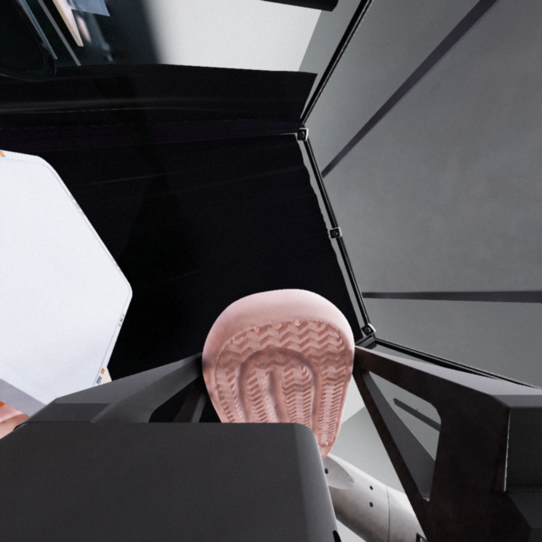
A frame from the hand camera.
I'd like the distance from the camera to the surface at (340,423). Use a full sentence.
Judging by eye, the surface at (340,423) is 140 millimeters from the camera.

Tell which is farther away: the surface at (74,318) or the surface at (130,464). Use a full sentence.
Seen from the camera, of the surface at (74,318) and the surface at (130,464) the further one is the surface at (74,318).

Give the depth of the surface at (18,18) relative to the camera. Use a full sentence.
Along the camera's viewing axis, the surface at (18,18) is 439 millimeters out.

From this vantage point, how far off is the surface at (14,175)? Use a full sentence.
The surface at (14,175) sits 192 millimeters from the camera.

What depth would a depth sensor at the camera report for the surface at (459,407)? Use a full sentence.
In camera coordinates, the surface at (459,407) has a depth of 51 millimeters.

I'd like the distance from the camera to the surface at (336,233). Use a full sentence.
The camera sees the surface at (336,233) at a depth of 1407 millimeters.

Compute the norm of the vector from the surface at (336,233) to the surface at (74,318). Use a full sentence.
A straight line from the surface at (336,233) to the surface at (74,318) would be 1464 millimeters long.

